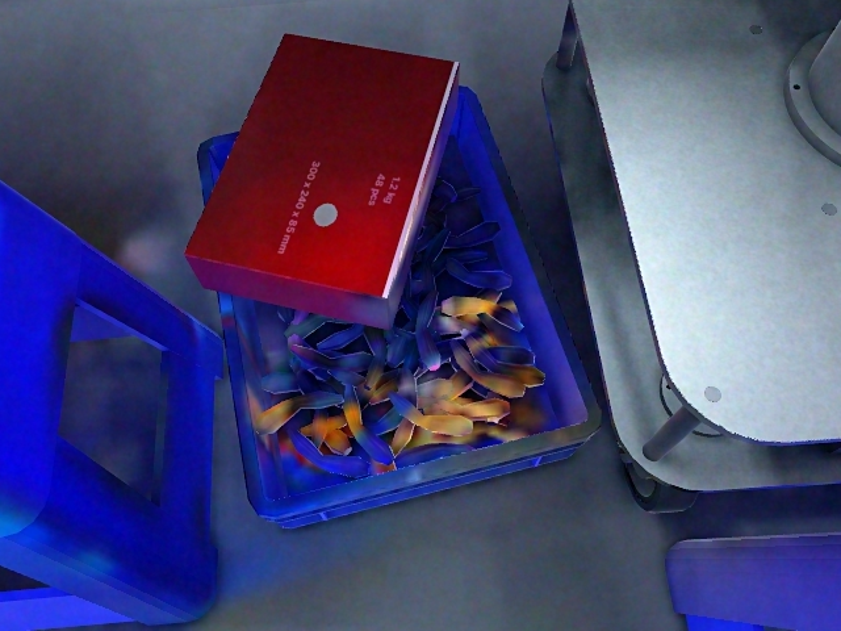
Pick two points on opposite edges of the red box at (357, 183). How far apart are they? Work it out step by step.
True size ~ 26.3 cm
Endpoints: (232, 146), (428, 204)
Size in the image = sqrt((428 - 232)**2 + (204 - 146)**2) = 204 px
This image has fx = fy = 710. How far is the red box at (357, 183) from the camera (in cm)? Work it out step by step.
Depth = focal length * true size / size in the image = 710 * 26.3 / 204 = 91.5 cm
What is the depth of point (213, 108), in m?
1.238
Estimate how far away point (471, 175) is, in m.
1.099
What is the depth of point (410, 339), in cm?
91.9
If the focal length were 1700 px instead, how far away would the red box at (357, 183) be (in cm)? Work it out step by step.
Depth = focal length * true size / size in the image = 1700 * 26.3 / 204 = 219.2 cm
